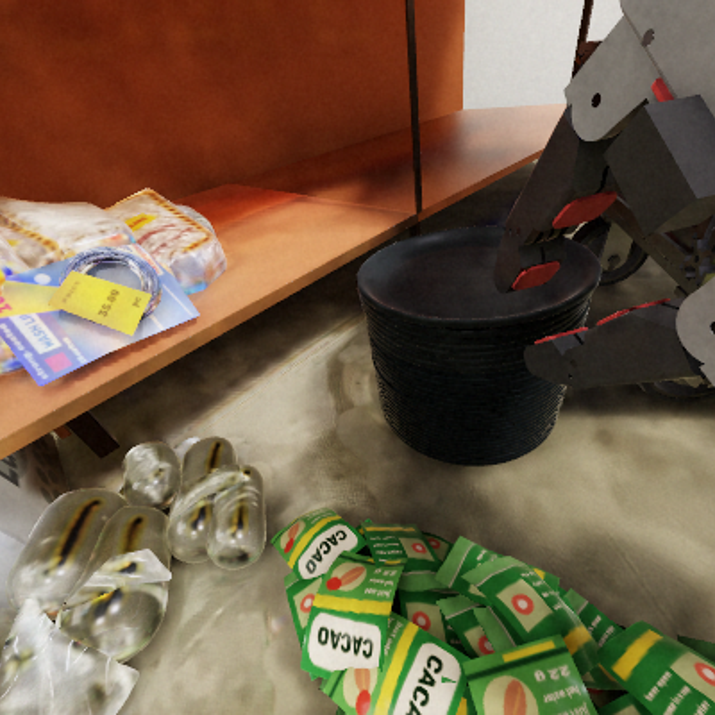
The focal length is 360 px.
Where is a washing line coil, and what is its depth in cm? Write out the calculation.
Position in the image: (58, 308)
Edge pixels: (65, 259), (107, 353)
Span in pixels = √((107 − 65)² + (353 − 259)²) = 103 px
Actual span ≈ 11.3 cm
Depth = focal length × actual span ÷ span in pixels = 360 × 11.3 ÷ 103 = 39.5 cm
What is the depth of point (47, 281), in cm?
36.9
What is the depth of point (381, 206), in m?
0.70
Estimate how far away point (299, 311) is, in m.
0.84
